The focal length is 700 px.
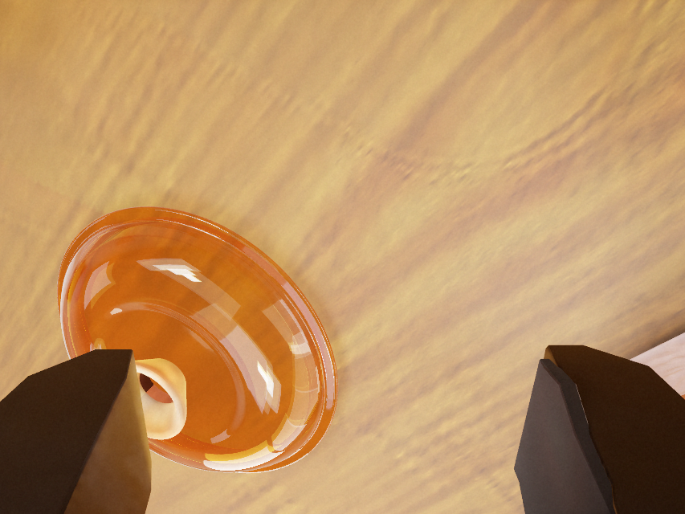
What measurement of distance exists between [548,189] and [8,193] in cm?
14.6

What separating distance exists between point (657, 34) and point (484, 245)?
0.052m

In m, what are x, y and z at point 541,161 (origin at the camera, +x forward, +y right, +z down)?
(0.138, 0.039, -0.019)

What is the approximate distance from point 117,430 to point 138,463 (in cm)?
1.1

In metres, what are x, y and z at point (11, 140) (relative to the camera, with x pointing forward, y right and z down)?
(0.185, -0.089, -0.031)

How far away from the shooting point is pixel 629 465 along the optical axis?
0.068 m

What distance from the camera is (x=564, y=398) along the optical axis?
0.249ft

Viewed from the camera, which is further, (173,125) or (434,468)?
(434,468)

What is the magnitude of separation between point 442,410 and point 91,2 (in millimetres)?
128

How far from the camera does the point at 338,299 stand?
172 mm

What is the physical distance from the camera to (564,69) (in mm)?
129

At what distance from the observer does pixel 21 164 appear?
0.616 ft

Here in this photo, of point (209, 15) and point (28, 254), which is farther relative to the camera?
point (28, 254)

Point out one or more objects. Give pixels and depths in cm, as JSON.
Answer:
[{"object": "orange transparent lid", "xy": [126, 284], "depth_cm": 17.2}]

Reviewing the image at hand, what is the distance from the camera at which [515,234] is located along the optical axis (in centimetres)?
14.7

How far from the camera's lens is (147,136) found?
16.9 cm

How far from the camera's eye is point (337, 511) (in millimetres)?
210

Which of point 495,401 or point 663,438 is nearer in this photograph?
point 663,438
